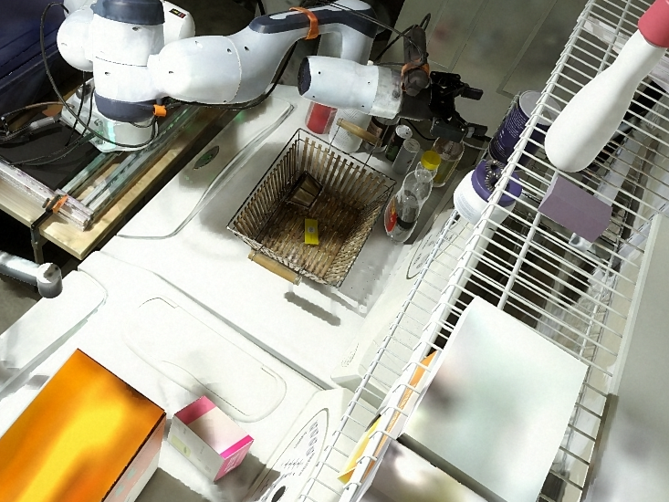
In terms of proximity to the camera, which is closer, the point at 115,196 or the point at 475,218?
the point at 475,218

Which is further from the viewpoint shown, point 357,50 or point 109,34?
point 357,50

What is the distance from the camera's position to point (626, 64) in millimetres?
742

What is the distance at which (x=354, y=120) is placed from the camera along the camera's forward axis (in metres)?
1.61

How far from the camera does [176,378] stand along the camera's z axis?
51.31 inches

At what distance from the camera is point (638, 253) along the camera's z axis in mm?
1291

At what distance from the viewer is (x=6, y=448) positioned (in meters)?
0.90

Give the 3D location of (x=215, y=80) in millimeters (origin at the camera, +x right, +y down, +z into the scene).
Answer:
(-186, -267, 1112)

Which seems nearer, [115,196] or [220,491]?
[220,491]

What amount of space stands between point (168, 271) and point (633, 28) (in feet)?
6.06

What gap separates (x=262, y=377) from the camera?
1347 mm

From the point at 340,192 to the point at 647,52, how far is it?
95.0 cm

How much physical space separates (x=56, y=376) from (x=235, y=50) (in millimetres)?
558

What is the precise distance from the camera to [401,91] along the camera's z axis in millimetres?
1237

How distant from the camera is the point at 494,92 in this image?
2770 millimetres

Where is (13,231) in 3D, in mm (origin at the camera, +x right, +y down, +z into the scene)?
(-962, -60, 2144)

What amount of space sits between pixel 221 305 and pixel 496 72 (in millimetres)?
1718
